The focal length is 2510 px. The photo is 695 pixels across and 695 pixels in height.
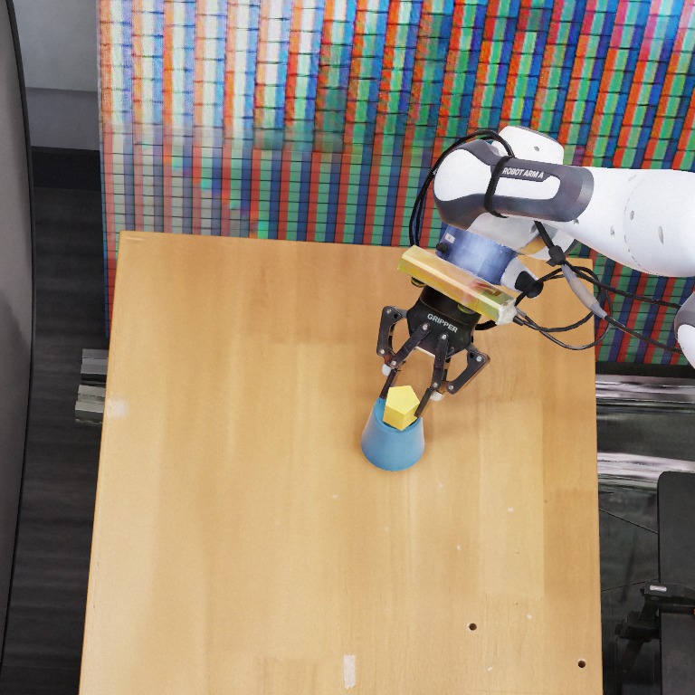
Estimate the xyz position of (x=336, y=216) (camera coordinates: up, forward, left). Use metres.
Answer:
(0.182, 3.496, 0.016)

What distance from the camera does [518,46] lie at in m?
3.19

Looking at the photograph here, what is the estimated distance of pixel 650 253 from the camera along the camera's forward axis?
2.56m

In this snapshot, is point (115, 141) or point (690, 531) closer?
point (690, 531)

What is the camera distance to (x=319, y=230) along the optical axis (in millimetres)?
3522

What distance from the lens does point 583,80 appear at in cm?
324.4

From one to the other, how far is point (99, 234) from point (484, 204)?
1.43 m

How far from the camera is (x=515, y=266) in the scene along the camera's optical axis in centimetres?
290.8

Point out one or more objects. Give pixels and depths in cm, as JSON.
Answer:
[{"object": "yellow block", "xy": [397, 398], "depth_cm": 293.4}]

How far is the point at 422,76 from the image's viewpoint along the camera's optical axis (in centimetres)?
324.2

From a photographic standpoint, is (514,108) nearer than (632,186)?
No

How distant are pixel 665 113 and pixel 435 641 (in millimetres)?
811

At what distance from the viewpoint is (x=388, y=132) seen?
10.955 ft

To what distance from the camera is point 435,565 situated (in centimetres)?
297.6

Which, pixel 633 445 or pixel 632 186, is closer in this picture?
pixel 632 186

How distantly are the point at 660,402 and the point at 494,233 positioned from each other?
46.43 inches

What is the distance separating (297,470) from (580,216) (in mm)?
584

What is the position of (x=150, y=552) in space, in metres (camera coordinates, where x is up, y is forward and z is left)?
(-0.242, 2.961, 0.232)
